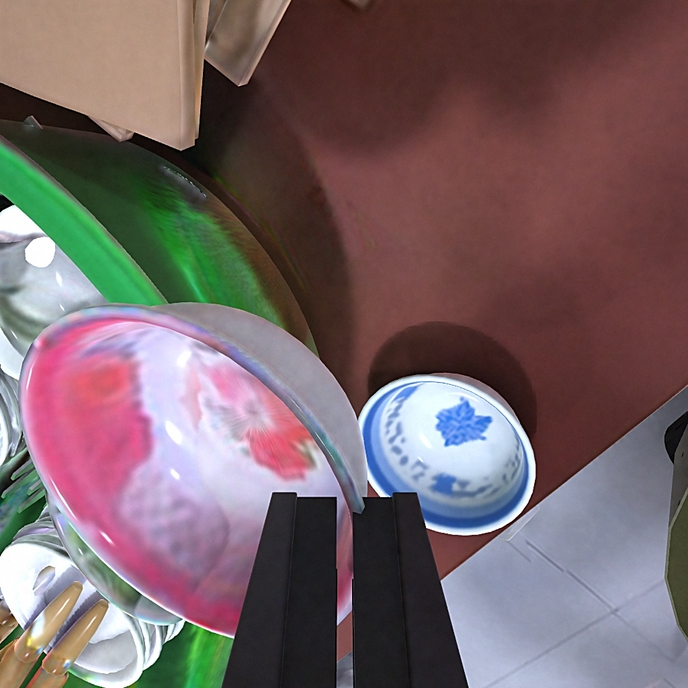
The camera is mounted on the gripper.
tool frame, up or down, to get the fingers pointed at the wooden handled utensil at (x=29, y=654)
Move down.
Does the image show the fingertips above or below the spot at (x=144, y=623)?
In the image, the fingertips are above the spot at (x=144, y=623).
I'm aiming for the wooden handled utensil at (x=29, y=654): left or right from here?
Left!
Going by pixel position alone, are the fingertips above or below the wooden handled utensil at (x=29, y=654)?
The fingertips appear above the wooden handled utensil at (x=29, y=654) in the picture.
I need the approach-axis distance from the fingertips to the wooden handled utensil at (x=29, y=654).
I'd say 151 mm.
